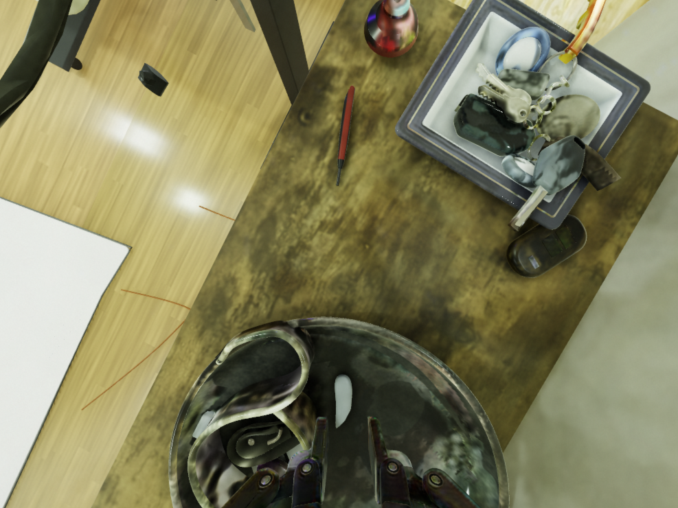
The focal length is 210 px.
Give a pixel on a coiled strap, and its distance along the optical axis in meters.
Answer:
[282, 439], 0.204 meters

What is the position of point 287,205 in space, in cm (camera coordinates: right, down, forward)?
(-5.0, -4.8, 21.2)

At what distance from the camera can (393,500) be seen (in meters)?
0.09

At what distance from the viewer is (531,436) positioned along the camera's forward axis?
0.20 meters

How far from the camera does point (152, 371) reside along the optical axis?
3.392ft

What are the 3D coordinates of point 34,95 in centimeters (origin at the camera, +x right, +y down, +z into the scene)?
(-136.7, -71.5, 98.5)

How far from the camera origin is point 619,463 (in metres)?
0.15

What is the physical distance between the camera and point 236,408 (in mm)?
178

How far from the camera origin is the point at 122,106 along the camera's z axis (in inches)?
38.24

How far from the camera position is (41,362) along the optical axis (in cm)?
104.3

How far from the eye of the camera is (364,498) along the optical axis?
0.700 ft

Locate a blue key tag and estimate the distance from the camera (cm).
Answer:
(527, 52), 17.1 cm

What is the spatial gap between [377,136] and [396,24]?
85mm

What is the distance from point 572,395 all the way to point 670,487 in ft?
0.21

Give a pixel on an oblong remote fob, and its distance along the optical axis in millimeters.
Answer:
(482,112), 180 millimeters

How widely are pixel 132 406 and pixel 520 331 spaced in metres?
1.56

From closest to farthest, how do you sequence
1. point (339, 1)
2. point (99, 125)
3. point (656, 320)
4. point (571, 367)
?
1. point (656, 320)
2. point (571, 367)
3. point (339, 1)
4. point (99, 125)

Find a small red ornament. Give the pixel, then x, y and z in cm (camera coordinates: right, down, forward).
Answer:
[382,36], at (3.8, -18.6, 17.8)

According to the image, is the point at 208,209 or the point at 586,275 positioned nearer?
the point at 586,275

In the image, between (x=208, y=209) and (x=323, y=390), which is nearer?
(x=323, y=390)

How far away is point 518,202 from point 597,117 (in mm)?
92
